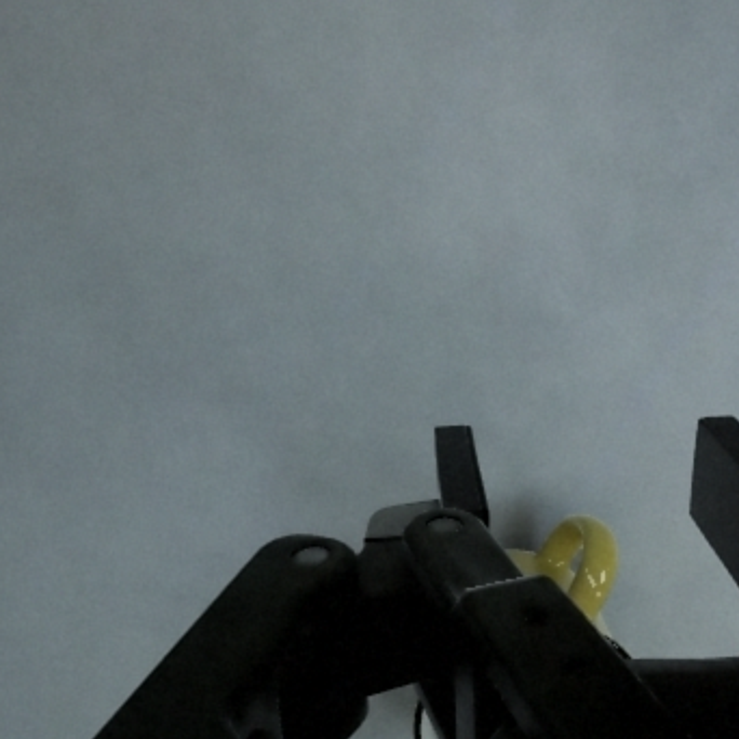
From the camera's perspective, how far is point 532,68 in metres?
0.372

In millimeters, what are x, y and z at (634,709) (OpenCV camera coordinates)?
(24, 31, 76)

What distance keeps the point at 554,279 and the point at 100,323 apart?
7.99 inches

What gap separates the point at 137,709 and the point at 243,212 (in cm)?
31.8

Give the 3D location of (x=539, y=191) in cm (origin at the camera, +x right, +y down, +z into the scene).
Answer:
(7.5, -7.8, 38.2)

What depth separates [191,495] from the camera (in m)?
0.414

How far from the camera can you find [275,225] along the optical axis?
0.388m

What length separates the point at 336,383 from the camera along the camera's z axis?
1.317 ft

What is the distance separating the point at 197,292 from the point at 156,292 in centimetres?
1.8

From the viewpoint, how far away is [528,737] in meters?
0.080

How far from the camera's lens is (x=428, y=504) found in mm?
139

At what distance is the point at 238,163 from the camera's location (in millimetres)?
384

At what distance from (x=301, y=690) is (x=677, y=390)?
323 mm

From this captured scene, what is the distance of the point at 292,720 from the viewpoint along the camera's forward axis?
0.117 metres

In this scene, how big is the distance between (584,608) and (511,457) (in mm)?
89

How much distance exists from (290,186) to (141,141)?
0.211 feet

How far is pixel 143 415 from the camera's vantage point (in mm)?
407

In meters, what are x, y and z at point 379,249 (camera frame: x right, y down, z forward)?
(0.005, -0.052, 0.389)
